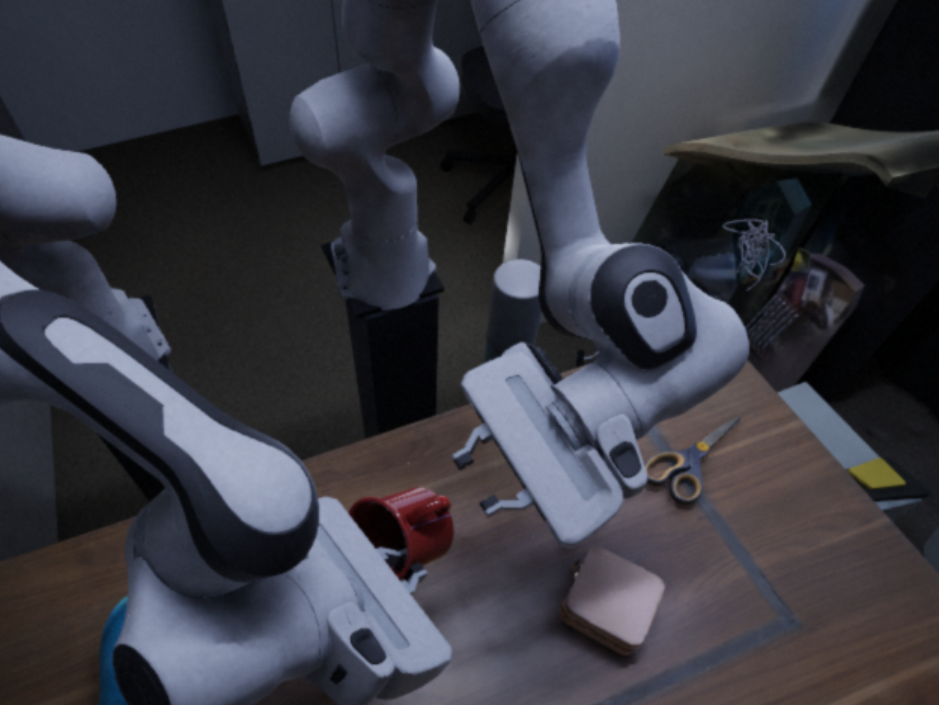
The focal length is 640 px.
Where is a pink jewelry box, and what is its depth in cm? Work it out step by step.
Pixel: (619, 612)
Edges: (593, 638), (631, 562)
Span in pixels = sqrt((631 - 593)**2 + (638 - 562)**2) = 85 px
Real span ~ 10.7 cm
Depth = focal length * real span / span in pixels = 640 * 10.7 / 85 = 80.6 cm
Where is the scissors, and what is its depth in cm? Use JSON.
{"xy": [688, 464], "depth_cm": 91.9}
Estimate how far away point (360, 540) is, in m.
0.620
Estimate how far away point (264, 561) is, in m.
0.419
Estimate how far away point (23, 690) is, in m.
0.795
